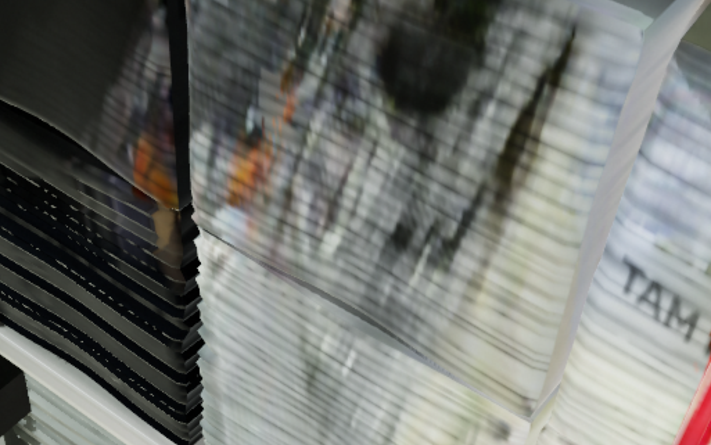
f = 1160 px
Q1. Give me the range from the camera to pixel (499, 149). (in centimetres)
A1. roughly 45.8 centimeters

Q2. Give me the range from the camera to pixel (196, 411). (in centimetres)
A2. roughly 76.4 centimeters

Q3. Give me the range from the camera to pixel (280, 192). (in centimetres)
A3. roughly 56.0 centimeters

